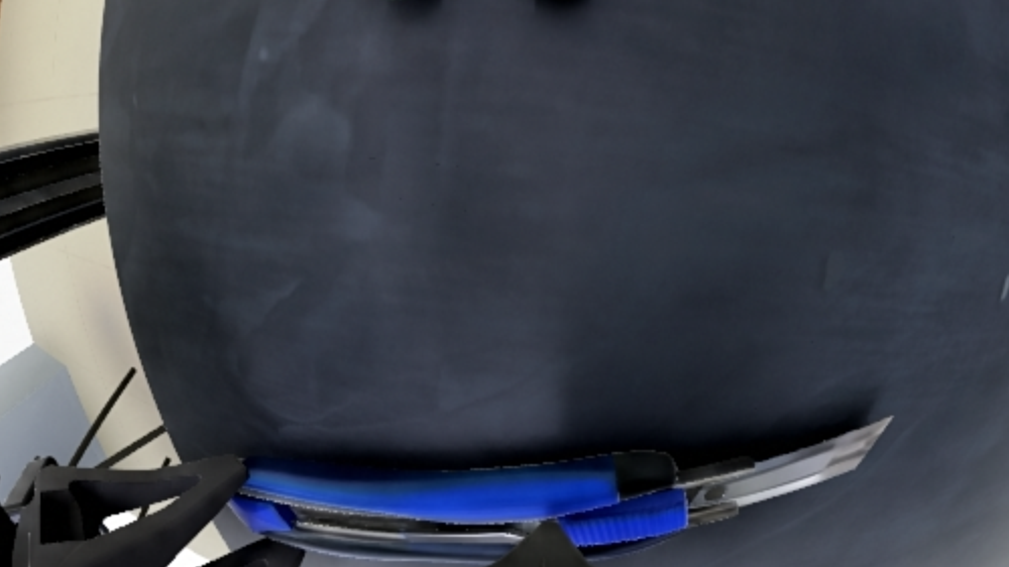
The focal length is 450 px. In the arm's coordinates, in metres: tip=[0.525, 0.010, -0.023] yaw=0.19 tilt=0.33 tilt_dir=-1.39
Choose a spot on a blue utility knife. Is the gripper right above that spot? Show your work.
Blue utility knife: at (412, 527)
Spot straight below the gripper: (552, 504)
Offset right in the picture ≈ -0.041 m
Offset up in the picture ≈ -0.017 m
Picture right, in the arm's axes = (cos(yaw), sin(yaw)) = (cos(0.19), sin(0.19)) = (0.982, 0.189)
Picture up, in the arm's axes = (-sin(yaw), cos(yaw)) = (-0.189, 0.982)
Move = offset right × picture right + offset up × picture up = -0.041 × (0.982, 0.189) + (-0.017) × (-0.189, 0.982) = (-0.037, -0.024) m
Target = tip + move = (0.525, 0.010) + (-0.037, -0.024) = (0.488, -0.014) m
Distance to move = √((-0.037)² + (-0.024)²) = 0.044 m
Lined up (within 0.02 m)? 0.044 ≥ 0.02, so no
